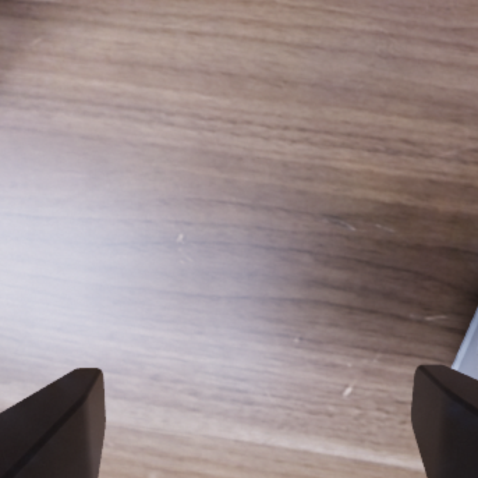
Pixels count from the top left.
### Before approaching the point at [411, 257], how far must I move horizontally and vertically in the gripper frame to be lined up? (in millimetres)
Move the gripper 74 mm to the right and 31 mm down.

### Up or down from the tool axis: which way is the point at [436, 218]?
To aim directly at the point at [436, 218], the end effector must shift, in its own frame, down.

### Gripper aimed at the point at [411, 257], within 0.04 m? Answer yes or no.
no

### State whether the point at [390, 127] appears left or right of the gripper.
My answer: right.

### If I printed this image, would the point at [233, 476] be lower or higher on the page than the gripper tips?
In the image, the point at [233, 476] appears lower than the gripper tips.

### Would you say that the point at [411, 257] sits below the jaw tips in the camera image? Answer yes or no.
No.

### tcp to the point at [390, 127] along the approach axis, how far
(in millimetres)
That'd be 181 mm.

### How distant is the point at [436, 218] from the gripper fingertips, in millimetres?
My estimate: 192 mm.

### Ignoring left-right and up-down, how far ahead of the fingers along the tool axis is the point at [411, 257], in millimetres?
About 169 mm.

